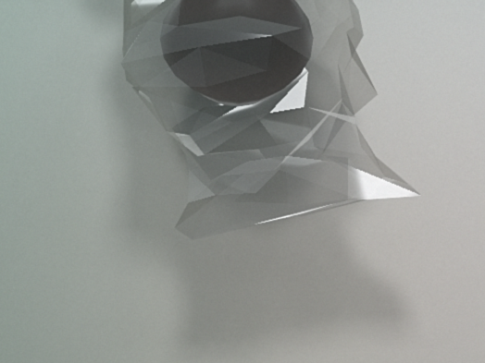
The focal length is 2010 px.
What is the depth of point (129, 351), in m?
0.31
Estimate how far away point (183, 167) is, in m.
0.33
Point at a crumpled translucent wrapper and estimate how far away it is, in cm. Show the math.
Location: (248, 92)
Opposite edges: (157, 120), (370, 78)
Apparent span = sqrt((370 - 157)**2 + (120 - 78)**2) = 217 px
True span ~ 3.5 cm
Depth = focal length * true span / apparent span = 2010 * 3.5 / 217 = 32.4 cm
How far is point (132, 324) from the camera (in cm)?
31.3
